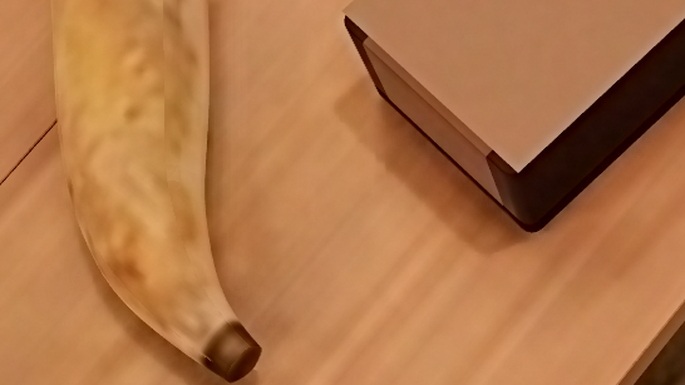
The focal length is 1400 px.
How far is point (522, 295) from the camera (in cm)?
29.9
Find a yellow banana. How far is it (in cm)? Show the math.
Pixel: (148, 236)
Edge pixels: (56, 109), (209, 88)
Apparent span = √((209 − 56)² + (109 − 88)²) = 154 px
Physical span ≈ 3.5 cm
Distance = focal length × physical span ÷ apparent span = 1400 × 3.5 ÷ 154 = 31.8 cm
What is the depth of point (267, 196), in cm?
32.2
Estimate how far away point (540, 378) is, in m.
0.29
